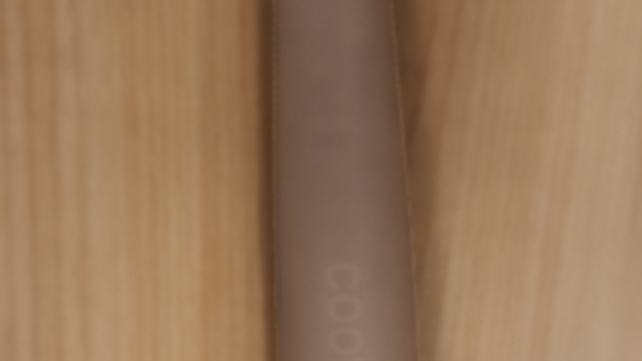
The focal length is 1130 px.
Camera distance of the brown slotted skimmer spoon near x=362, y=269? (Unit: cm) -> 18.2
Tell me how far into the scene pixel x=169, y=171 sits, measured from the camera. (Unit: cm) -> 19.8
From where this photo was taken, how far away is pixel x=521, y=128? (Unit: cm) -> 19.5
